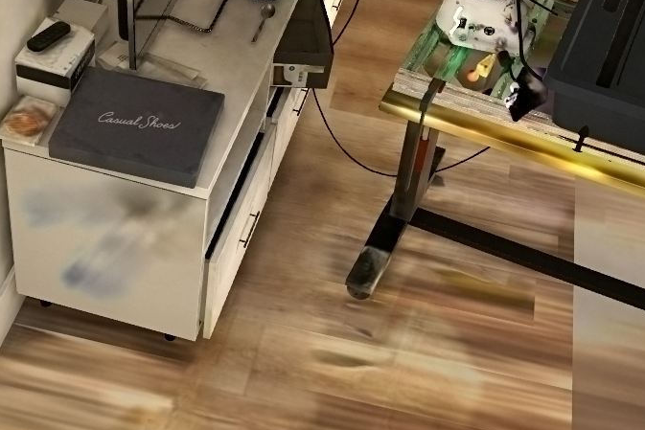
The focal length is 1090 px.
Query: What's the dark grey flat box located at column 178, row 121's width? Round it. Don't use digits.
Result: thirty-one centimetres
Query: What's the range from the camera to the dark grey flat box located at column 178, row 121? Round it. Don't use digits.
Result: two hundred thirty centimetres
